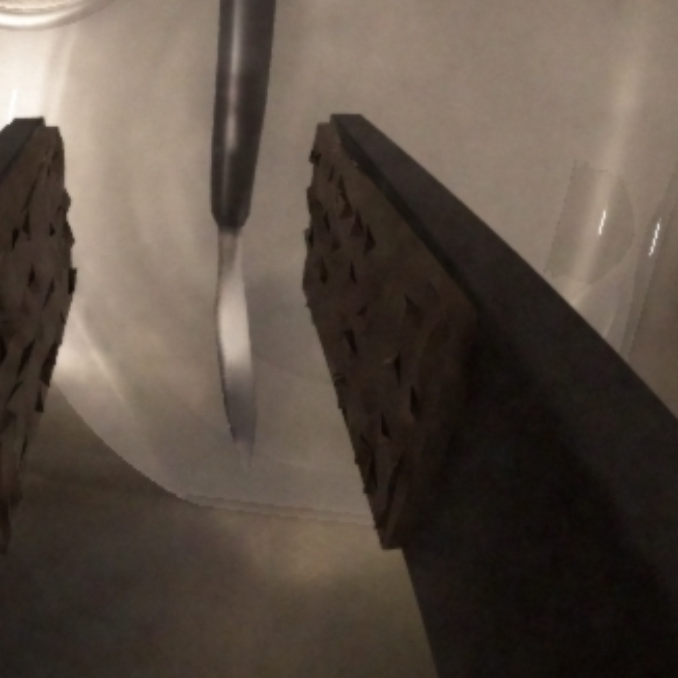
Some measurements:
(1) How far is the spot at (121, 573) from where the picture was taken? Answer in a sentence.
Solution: The spot at (121, 573) sits about 6.2 inches away.
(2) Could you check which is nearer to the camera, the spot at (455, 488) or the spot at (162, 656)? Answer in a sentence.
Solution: The closer one is the spot at (455, 488).
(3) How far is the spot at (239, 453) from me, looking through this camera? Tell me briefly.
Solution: Around 7.3 inches.
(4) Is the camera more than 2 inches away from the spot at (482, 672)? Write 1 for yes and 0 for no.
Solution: 0
